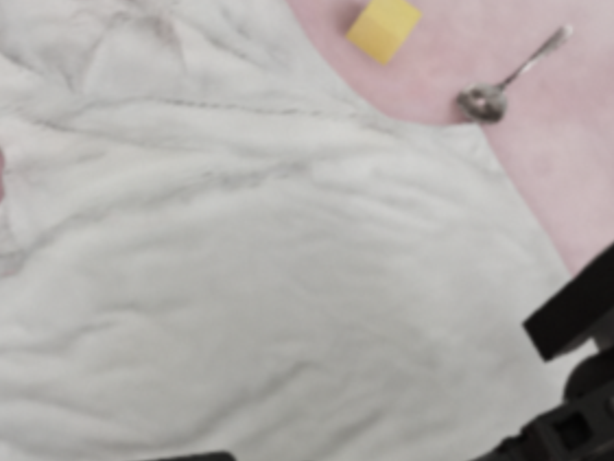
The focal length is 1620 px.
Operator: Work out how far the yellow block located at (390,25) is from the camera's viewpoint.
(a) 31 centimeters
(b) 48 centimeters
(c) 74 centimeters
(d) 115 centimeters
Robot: d
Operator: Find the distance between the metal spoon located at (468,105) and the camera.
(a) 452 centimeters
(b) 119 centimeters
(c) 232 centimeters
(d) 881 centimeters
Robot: b
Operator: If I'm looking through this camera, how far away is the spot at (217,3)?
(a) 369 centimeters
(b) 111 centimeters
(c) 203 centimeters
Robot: b
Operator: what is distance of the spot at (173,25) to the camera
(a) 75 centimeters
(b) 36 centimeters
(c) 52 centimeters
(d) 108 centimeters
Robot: d
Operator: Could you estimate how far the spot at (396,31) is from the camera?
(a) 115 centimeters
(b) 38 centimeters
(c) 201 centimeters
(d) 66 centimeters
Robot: a
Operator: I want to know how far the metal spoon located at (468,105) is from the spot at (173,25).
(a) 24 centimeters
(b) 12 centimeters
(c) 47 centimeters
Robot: a
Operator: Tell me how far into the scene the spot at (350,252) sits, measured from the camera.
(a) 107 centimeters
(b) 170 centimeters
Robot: a
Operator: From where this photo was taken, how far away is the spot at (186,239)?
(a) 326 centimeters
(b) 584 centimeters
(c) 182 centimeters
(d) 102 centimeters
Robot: d
